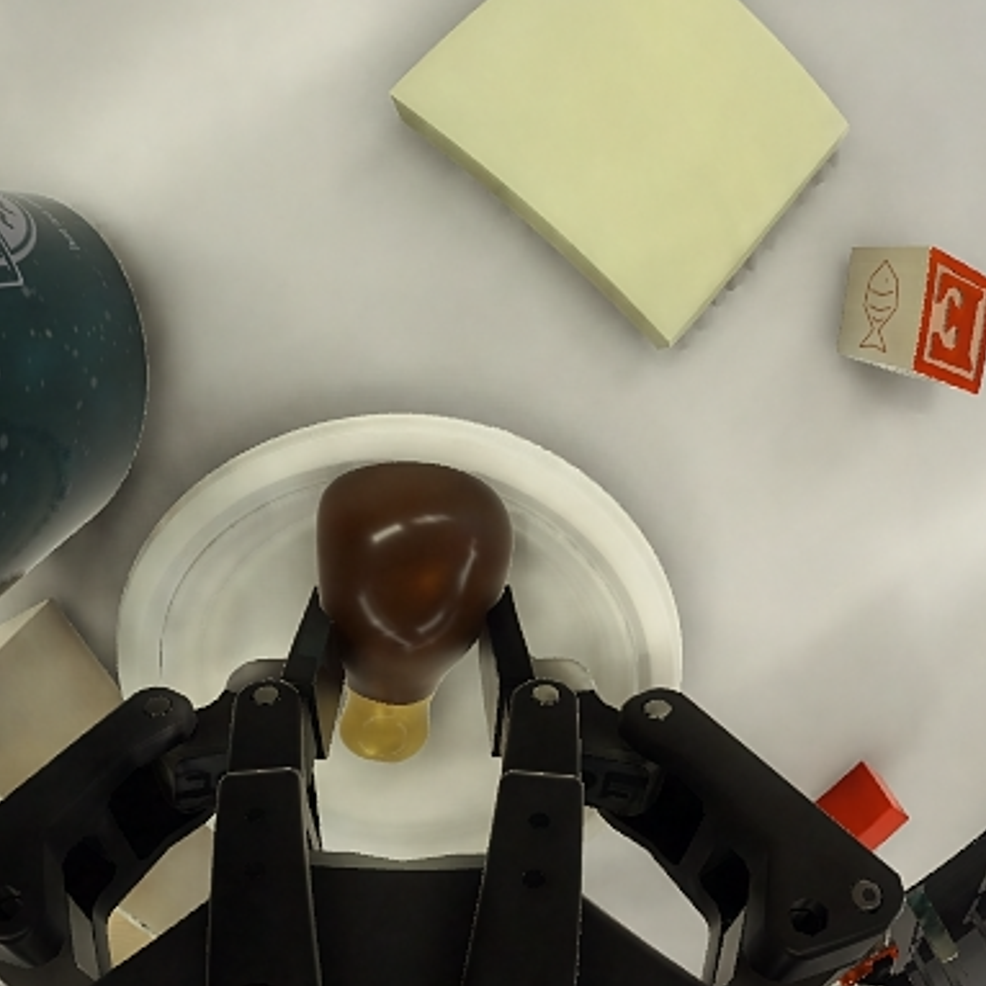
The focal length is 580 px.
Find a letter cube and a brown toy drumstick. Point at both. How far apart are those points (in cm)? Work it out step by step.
Letter cube: at (925, 323), depth: about 9.1 cm
Brown toy drumstick: at (441, 539), depth: about 11.0 cm
Difference across the image: about 11.8 cm
Depth difference = 11.0 - 9.1 = 1.9 cm
Total distance = sqrt(difference across the image^2 + depth difference^2) = sqrt(11.8^2 + 1.9^2) = 12.0 cm
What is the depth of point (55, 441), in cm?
8.9
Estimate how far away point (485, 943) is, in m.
0.05
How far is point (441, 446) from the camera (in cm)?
12.0
